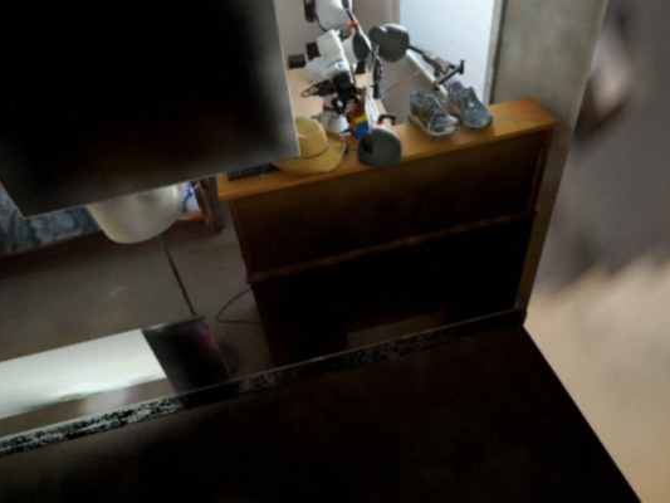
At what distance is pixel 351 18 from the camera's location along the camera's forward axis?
2.03 m

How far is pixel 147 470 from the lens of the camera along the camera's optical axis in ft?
7.42

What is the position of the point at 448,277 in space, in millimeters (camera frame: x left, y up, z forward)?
(-517, -118, 2361)

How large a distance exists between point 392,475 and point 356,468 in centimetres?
15.6

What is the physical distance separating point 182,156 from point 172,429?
142.9 centimetres

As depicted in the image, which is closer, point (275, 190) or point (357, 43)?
point (275, 190)

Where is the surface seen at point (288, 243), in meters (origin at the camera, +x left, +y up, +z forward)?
(0.184, 0.032, 2.011)

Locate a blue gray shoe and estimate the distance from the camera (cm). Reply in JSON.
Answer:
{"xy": [435, 126], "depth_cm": 186.7}

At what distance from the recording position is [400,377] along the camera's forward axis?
250.2cm

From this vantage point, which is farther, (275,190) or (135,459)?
(135,459)

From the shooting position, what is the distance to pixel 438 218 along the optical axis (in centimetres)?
211.8

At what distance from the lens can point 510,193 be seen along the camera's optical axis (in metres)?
2.12

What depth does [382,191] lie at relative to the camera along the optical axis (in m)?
1.96

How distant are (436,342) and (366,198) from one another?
1019mm

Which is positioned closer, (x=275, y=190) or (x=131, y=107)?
(x=131, y=107)

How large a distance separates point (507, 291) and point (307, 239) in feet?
3.65

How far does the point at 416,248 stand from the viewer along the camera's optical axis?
7.169 ft

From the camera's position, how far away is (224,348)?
268.4 centimetres
